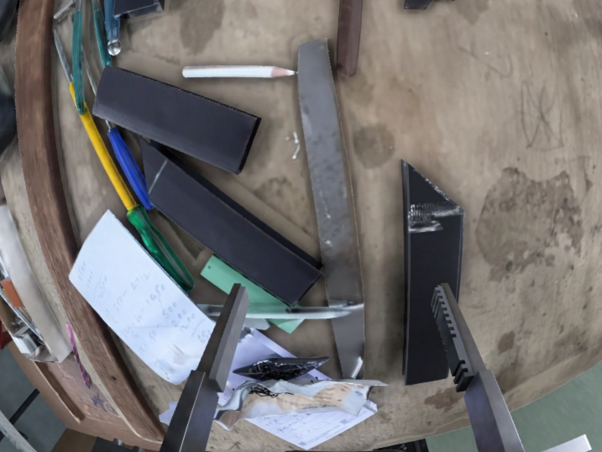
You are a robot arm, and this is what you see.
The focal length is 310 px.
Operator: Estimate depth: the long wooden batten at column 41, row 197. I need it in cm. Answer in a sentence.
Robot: The range from the camera to the long wooden batten at column 41, row 197 is 22.5 cm.
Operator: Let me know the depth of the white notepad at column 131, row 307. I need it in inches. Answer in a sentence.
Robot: The white notepad at column 131, row 307 appears at a camera distance of 9.3 in.
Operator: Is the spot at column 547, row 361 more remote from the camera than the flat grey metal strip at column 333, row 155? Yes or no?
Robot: Yes.
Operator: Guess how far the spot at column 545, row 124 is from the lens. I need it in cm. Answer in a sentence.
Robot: In camera coordinates, the spot at column 545, row 124 has a depth of 17.7 cm.
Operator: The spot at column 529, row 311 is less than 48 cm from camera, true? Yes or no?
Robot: Yes.
